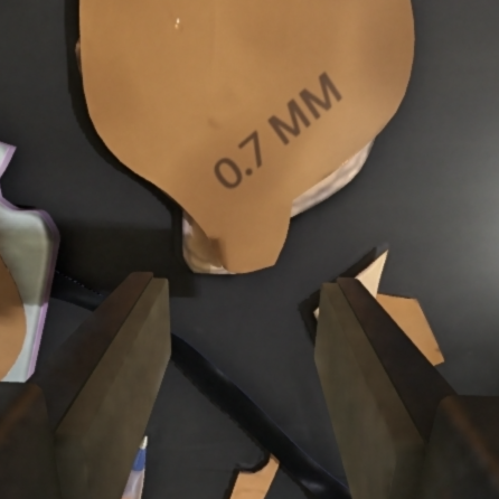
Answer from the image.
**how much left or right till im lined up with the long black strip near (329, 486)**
2.6cm right.

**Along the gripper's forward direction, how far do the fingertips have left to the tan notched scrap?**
Approximately 2.4cm.

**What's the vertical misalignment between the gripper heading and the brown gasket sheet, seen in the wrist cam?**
4.8cm up.

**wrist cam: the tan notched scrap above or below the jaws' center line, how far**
7.0cm down.

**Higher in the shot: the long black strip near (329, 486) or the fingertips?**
The fingertips.

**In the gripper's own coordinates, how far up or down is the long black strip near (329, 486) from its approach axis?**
6.6cm down.

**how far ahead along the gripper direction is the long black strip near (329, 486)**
Approximately 2.1cm.

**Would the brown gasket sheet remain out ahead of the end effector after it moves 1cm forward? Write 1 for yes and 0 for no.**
1

